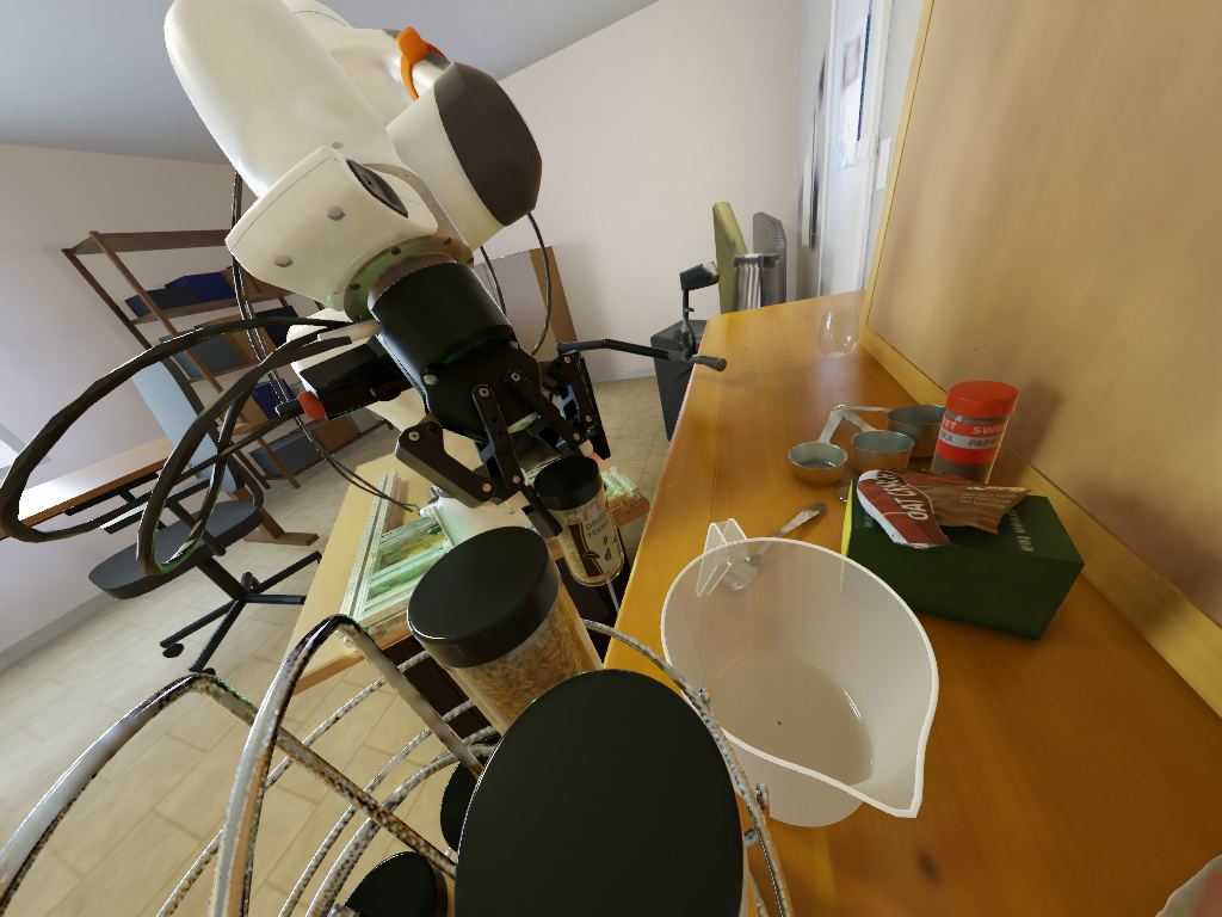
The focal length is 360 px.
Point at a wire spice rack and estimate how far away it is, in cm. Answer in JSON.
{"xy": [12, 859], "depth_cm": 4.5}
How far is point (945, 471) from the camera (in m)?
0.380
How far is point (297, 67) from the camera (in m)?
0.189
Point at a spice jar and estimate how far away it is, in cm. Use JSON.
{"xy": [592, 539], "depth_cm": 24.1}
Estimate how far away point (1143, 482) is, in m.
0.256
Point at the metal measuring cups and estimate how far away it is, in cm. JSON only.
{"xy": [808, 459], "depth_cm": 50.1}
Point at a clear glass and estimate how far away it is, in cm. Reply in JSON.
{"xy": [837, 327], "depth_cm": 74.5}
